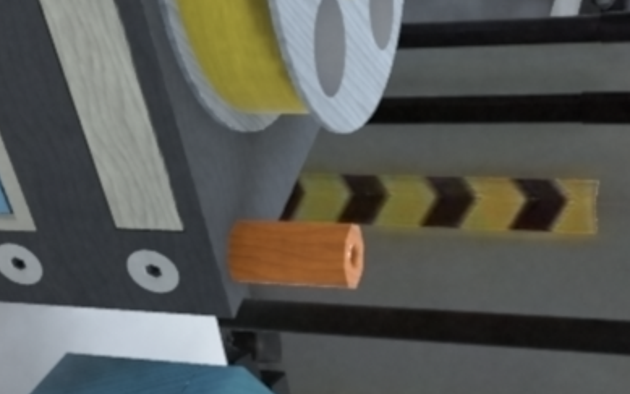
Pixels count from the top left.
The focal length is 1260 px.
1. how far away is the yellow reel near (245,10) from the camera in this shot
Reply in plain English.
Roughly 0.394 m from the viewpoint.
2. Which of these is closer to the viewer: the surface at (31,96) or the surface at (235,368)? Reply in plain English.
The closer one is the surface at (31,96).
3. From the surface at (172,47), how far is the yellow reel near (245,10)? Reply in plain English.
The distance is about 0.028 m.
